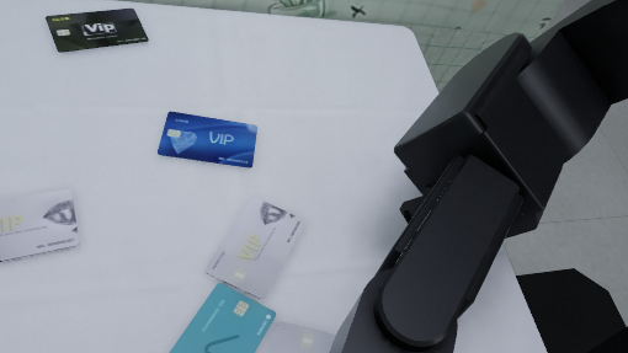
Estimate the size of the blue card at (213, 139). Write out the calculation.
True size ~ 8.6 cm
Opposite edges: (162, 132), (254, 146)
Apparent size = sqrt((254 - 162)**2 + (146 - 132)**2) = 93 px
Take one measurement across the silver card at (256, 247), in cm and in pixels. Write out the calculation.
True size ~ 5.4 cm
Opposite edges: (229, 232), (284, 262)
Apparent size = sqrt((284 - 229)**2 + (262 - 232)**2) = 63 px
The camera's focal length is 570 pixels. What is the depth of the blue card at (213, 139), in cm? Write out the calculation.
Distance = focal length * true size / apparent size = 570 * 8.6 / 93 = 52.7 cm
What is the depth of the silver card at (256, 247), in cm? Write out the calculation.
Distance = focal length * true size / apparent size = 570 * 5.4 / 63 = 48.9 cm
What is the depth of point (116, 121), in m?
0.530
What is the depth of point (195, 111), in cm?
56.7
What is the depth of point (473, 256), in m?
0.336
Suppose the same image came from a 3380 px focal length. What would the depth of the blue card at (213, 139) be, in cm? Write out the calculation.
Distance = focal length * true size / apparent size = 3380 * 8.6 / 93 = 312.6 cm
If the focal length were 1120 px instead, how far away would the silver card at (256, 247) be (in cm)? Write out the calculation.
Distance = focal length * true size / apparent size = 1120 * 5.4 / 63 = 96.0 cm
